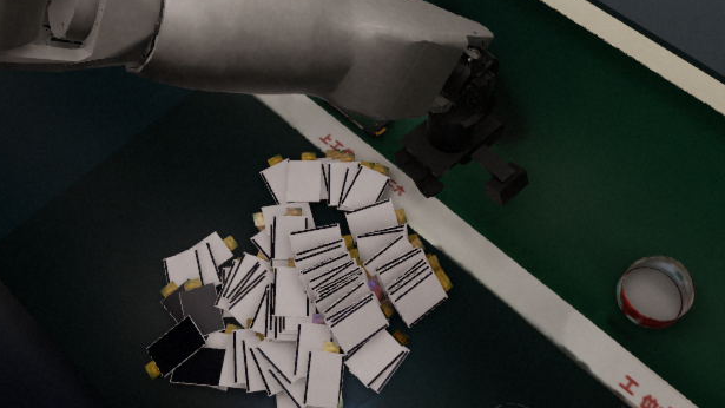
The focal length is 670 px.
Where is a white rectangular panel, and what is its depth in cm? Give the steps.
Pixel: (371, 321)
Edge pixels: (337, 340), (389, 304)
Apparent size = sqrt((389 - 337)**2 + (340 - 304)**2) = 63 px
Real size ~ 7.7 cm
Depth = focal length * real size / apparent size = 670 * 7.7 / 63 = 81.9 cm
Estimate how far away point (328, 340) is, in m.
0.82
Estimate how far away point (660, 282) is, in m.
0.87
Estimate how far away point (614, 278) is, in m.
0.87
